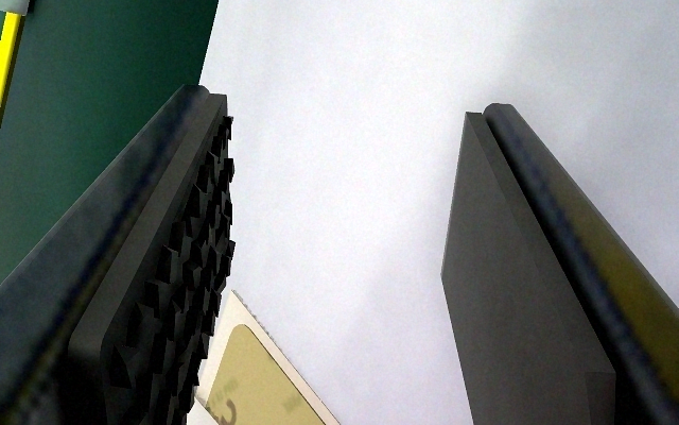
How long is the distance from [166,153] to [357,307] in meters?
0.08

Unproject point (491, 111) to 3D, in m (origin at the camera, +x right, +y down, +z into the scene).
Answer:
(0.019, -0.012, 0.084)

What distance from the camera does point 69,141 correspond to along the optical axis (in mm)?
382

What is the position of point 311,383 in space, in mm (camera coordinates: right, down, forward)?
(-6, 38, 152)

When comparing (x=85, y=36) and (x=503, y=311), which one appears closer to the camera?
(x=503, y=311)

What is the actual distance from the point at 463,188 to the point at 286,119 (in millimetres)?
87

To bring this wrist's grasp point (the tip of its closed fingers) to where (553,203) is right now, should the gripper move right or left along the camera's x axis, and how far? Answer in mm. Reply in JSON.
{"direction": "right", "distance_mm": 19}

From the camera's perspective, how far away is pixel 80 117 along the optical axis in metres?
0.37

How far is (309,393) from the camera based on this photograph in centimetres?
15.2

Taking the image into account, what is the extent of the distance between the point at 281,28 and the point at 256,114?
0.88 inches

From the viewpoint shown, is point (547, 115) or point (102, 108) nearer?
point (547, 115)

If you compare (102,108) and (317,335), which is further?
(102,108)

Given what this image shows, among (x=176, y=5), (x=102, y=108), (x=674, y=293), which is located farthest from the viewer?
(x=102, y=108)

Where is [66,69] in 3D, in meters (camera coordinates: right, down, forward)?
(-0.157, -0.082, 0.394)

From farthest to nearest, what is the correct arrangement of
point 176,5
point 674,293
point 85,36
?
point 85,36, point 176,5, point 674,293

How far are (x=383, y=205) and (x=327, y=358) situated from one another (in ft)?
0.12

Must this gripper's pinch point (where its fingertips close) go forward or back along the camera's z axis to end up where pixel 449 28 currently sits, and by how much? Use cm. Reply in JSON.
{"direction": "forward", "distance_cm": 3.6}

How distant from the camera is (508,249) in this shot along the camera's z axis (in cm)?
6.1

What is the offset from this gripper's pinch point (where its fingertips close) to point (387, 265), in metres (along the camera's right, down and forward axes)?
(0.009, 0.013, 0.045)

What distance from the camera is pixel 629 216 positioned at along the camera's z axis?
0.10 meters

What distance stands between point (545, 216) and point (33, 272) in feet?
0.14

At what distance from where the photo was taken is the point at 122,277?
0.05m

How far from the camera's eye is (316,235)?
0.502 feet

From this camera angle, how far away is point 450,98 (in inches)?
4.94

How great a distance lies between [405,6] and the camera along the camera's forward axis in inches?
5.34

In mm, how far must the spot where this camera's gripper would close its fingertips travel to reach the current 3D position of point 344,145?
58
